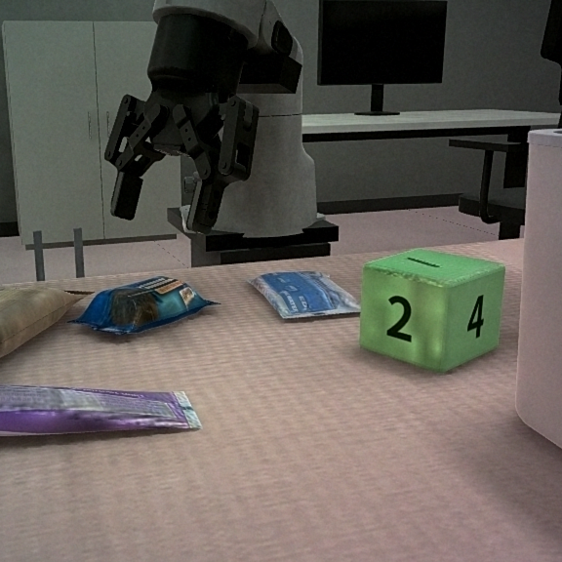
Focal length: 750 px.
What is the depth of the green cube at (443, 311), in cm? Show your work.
Real size ≈ 10.0 cm
Endpoints: (361, 304), (500, 317)
Size in pixels = sqrt((500 - 361)^2 + (317 - 304)^2) = 140 px
Depth = focal length * real size / size in pixels = 750 * 10.0 / 140 = 53.6 cm
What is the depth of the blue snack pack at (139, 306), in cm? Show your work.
Real size ≈ 10.6 cm
Endpoints: (75, 323), (196, 292)
Size in pixels = sqrt((196 - 75)^2 + (323 - 292)^2) = 125 px
Depth = focal length * real size / size in pixels = 750 * 10.6 / 125 = 63.6 cm
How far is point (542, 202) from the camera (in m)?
0.39
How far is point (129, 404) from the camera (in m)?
0.44
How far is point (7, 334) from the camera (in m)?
0.53
